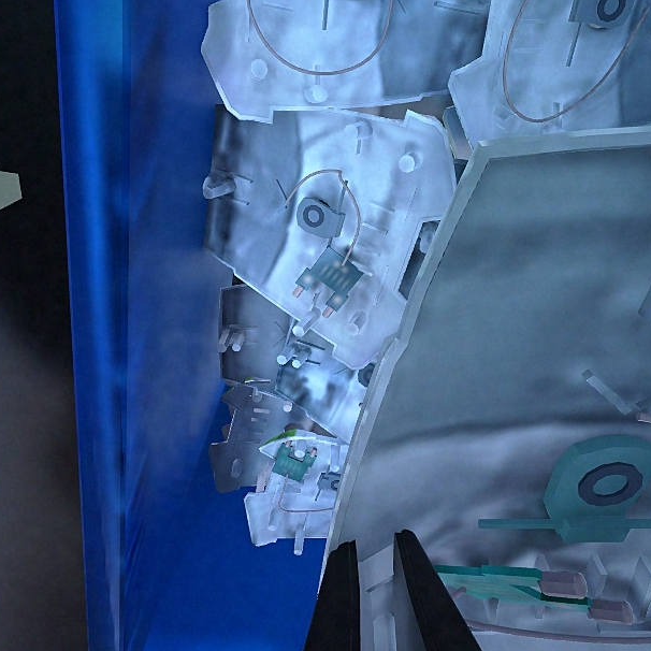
Input: Please compute the straight-line distance between point <170, 32> and point <529, 490>. [metres]
Output: It comes to 0.143 m.
Input: need distance point <219, 618> to point <419, 420>
[metres]
Output: roughly 0.278 m
Input: What depth would a depth sensor at the camera report for point <501, 125> (metres)?
Output: Roughly 0.177 m.
Input: Please estimate how far point <501, 125> lies from point <319, 625>. [metres]
Output: My estimate is 0.175 m.
Input: So how far away from us is point <281, 2> in this picture (metres)?
Output: Somewhere near 0.172 m.
Input: What's the range from the camera to point <419, 420> (metres)?
Output: Maybe 0.065 m.
Input: How far is point <319, 625> from me, looking through this camera (metres)?
Output: Roughly 0.056 m.
Input: Of the two, point <170, 32> and point <219, 618>, which one is farther back?
Output: My answer is point <219, 618>.
